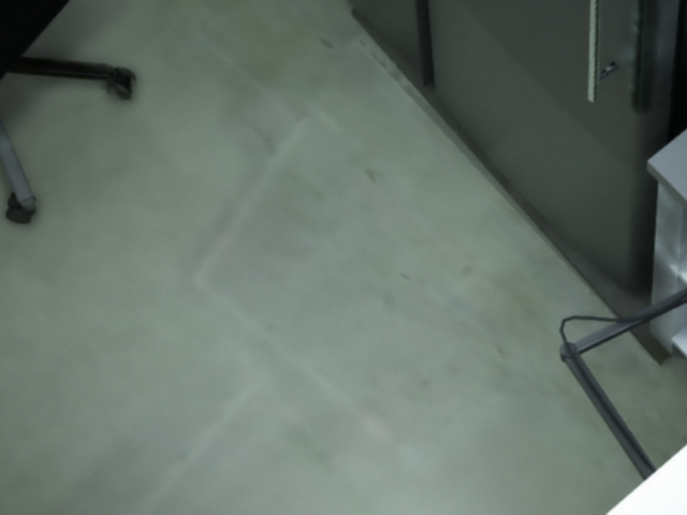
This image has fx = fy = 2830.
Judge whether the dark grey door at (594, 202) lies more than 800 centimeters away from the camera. Nope
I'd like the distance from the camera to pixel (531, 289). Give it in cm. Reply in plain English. Pixel (531, 289) sits about 588 centimeters away.
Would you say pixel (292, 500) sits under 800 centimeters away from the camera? Yep
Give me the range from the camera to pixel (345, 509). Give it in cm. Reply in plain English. Maybe 574 centimeters.
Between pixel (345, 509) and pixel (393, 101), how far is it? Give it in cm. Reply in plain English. Close to 92 centimeters.
